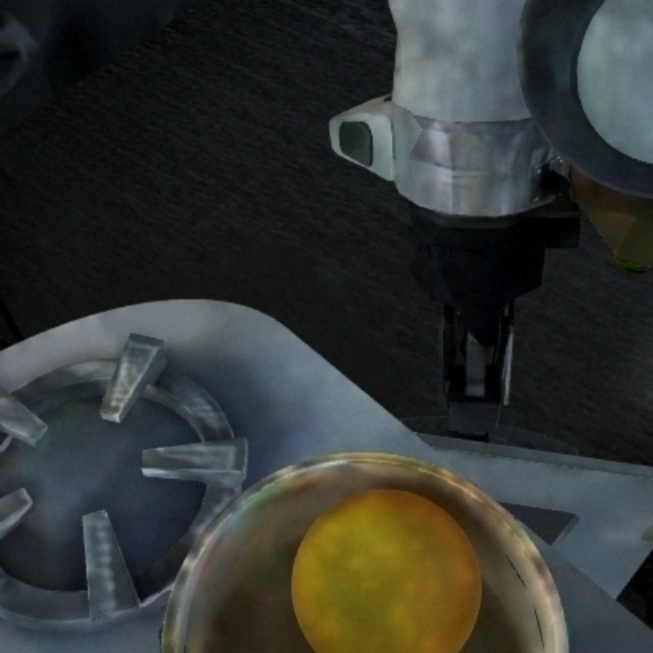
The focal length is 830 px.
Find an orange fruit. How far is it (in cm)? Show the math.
Pixel: (368, 610)
Opposite edges: (291, 587), (481, 587)
Size in pixels = 481 - 291 = 190 px
True size: about 6.3 cm
Distance = focal length * true size / size in pixels = 830 * 6.3 / 190 = 27.5 cm
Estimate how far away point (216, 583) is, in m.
0.295
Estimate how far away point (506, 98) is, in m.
0.361
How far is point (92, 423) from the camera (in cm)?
40.0
